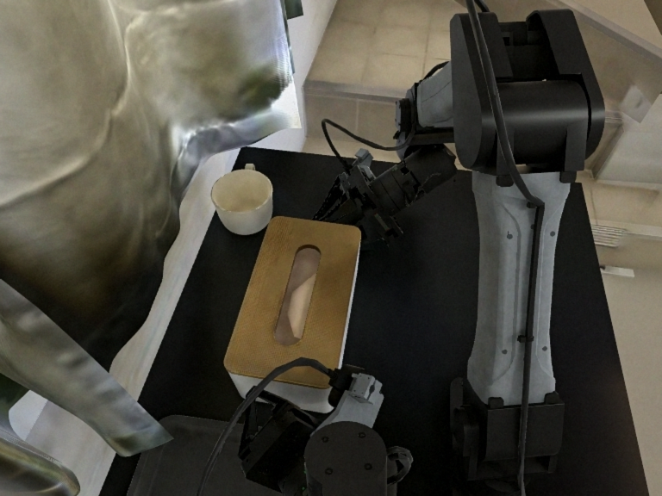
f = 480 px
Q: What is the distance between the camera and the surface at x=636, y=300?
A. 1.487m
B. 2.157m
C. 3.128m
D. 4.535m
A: A
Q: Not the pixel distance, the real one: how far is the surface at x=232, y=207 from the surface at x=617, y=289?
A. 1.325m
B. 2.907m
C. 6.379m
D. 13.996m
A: A
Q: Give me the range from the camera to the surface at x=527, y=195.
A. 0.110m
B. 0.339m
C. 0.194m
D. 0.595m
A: B
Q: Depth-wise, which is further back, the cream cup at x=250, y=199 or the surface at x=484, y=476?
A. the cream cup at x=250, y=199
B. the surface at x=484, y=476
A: A
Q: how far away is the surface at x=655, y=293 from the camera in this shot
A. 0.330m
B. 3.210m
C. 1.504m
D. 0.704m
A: C
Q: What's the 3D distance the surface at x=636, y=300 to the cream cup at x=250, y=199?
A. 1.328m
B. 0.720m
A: A
